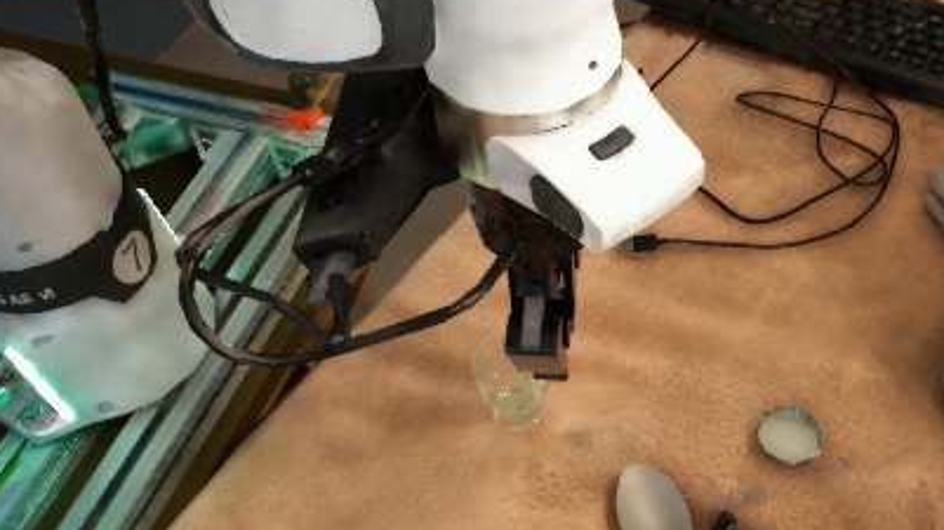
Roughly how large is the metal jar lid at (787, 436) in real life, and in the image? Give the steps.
Physical size ≈ 4.4 cm
Edge pixels: (756, 436), (823, 436)
Apparent size = 823 - 756 = 67 px
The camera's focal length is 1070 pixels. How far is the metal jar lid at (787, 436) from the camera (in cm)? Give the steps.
Depth = focal length · physical size / apparent size = 1070 · 4.4 / 67 = 70.3 cm
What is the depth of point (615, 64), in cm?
45.7
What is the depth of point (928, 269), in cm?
79.2
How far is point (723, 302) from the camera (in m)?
0.776
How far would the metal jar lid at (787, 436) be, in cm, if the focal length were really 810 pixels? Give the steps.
Depth = focal length · physical size / apparent size = 810 · 4.4 / 67 = 53.2 cm
